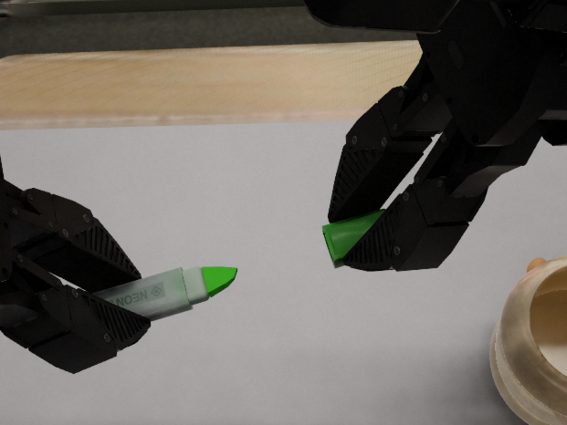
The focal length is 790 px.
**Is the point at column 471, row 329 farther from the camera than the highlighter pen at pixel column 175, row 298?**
yes

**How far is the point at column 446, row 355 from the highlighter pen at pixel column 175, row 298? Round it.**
around 24 centimetres

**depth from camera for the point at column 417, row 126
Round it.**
around 37 centimetres

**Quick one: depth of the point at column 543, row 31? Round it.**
around 27 centimetres

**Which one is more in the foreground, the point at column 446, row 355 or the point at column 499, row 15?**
the point at column 499, row 15

